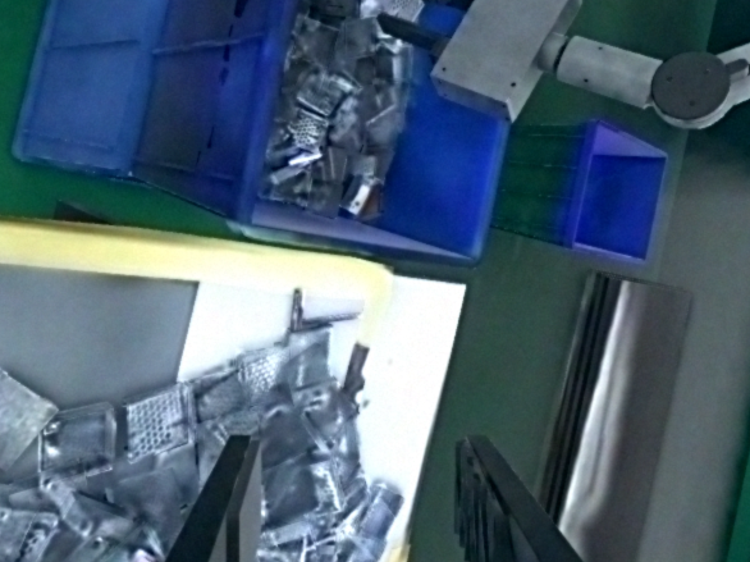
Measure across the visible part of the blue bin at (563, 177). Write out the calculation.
True size ~ 34.9 cm
Edges: (566, 249), (593, 120)
Size in pixels = sqrt((593 - 566)**2 + (249 - 120)**2) = 132 px
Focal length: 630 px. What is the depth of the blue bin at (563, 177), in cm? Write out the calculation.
Distance = focal length * true size / size in pixels = 630 * 34.9 / 132 = 166.6 cm
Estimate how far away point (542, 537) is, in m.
0.130
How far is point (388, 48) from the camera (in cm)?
79.2
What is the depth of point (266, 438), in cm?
47.0
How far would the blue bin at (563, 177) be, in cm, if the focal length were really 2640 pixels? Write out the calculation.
Distance = focal length * true size / size in pixels = 2640 * 34.9 / 132 = 698.0 cm
